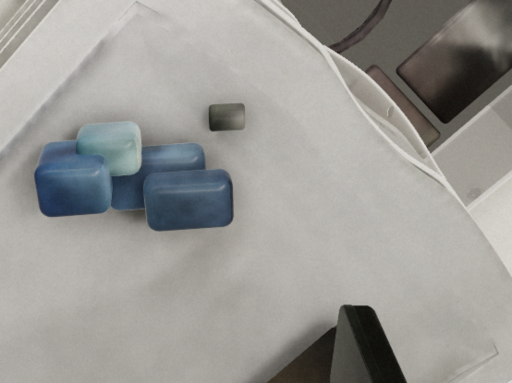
Question: Q: lateral offset of the spot at <257, 298> from the end effector's fingertips. Measure in centimetres. A rough figure will do.
Answer: 3 to the right

Question: what is distance of the spot at <493, 17> to the camera
Measure in centimetres. A rough figure will do.
Answer: 30

Question: What left-right and up-down translation of the end effector aligns it with the spot at <341, 195>, leaving depth alone, in centimetres? A rough figure will do.
Answer: 5 to the right and 0 up

Question: Q: Based on the wrist camera image, which vertical direction must the end effector shift to point directly at the spot at <493, 17>?
Answer: up

Question: Could you estimate how far the spot at <257, 298> is from the camera, in centimetres? A rough figure will do.
Answer: 24

Question: Figure out whether the spot at <493, 17> lies left or right of the hand.
Answer: right

